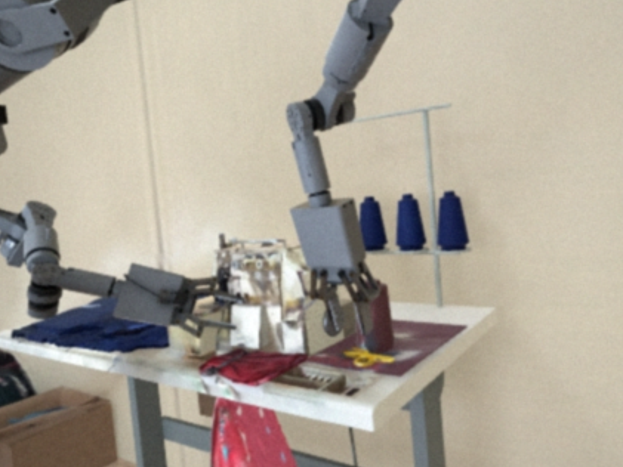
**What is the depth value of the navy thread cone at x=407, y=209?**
45.3 in

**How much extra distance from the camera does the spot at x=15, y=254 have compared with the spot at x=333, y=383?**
14.5 in

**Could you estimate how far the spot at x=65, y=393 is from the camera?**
98.3 in

